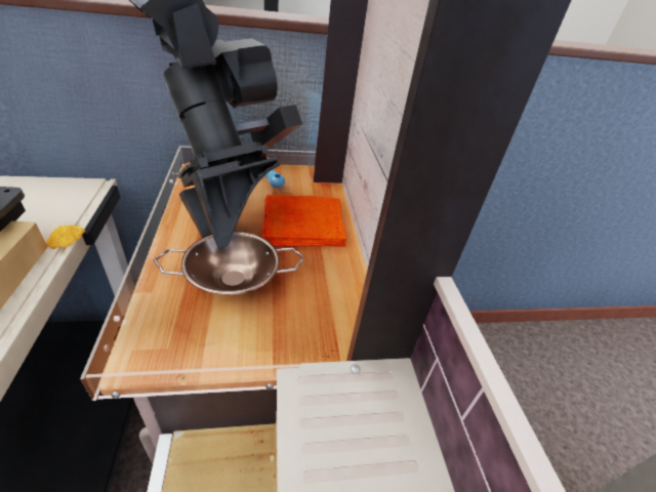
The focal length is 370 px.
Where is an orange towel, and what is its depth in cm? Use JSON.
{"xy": [290, 216], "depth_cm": 50.8}
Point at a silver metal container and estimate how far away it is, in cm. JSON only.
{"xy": [210, 267], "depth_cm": 42.0}
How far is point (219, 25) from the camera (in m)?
0.52
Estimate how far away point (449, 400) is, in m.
0.26
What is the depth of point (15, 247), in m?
0.41
